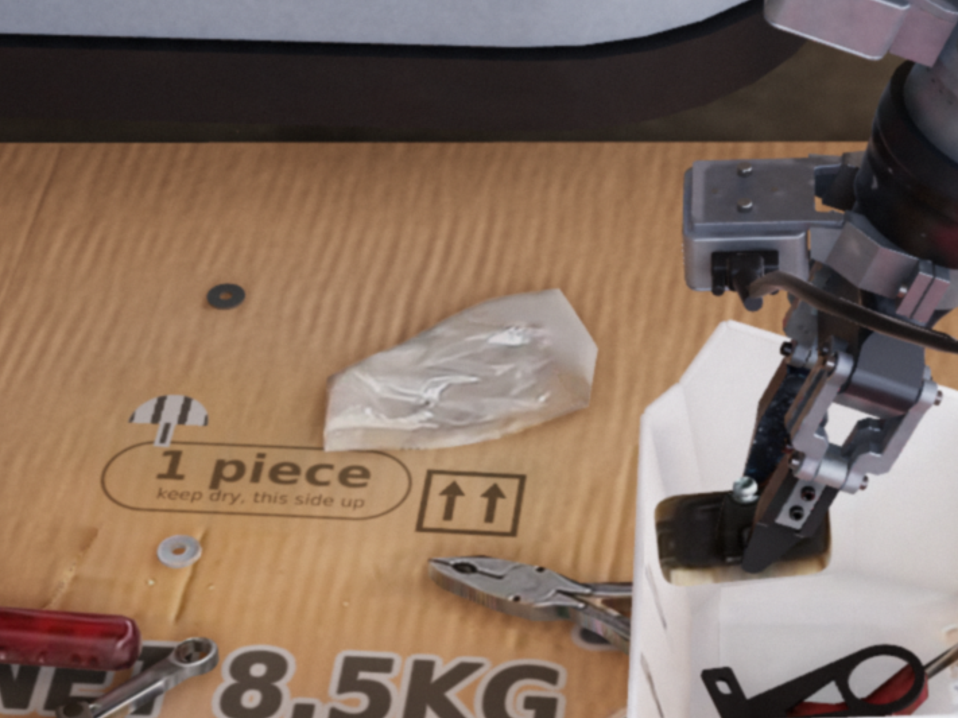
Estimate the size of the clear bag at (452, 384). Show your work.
Actual span ≈ 13.3 cm
Edges: (323, 433), (588, 333)
Apparent span = sqrt((588 - 323)^2 + (433 - 333)^2) = 283 px
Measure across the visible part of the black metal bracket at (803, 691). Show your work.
Actual span ≈ 8.3 cm
Edges: (714, 704), (925, 674)
Apparent span = sqrt((925 - 714)^2 + (704 - 674)^2) = 213 px
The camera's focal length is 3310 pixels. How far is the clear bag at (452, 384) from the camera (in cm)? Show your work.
Distance from the camera = focal length * actual span / apparent span = 3310 * 13.3 / 283 = 155.6 cm
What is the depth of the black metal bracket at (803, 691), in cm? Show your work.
Distance from the camera = focal length * actual span / apparent span = 3310 * 8.3 / 213 = 129.0 cm
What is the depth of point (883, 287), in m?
1.10
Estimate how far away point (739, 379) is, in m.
1.29
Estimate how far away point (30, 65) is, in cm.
153.4
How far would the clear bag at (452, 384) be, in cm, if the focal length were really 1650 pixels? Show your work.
Distance from the camera = focal length * actual span / apparent span = 1650 * 13.3 / 283 = 77.5 cm
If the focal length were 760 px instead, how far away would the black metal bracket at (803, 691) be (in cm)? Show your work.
Distance from the camera = focal length * actual span / apparent span = 760 * 8.3 / 213 = 29.6 cm
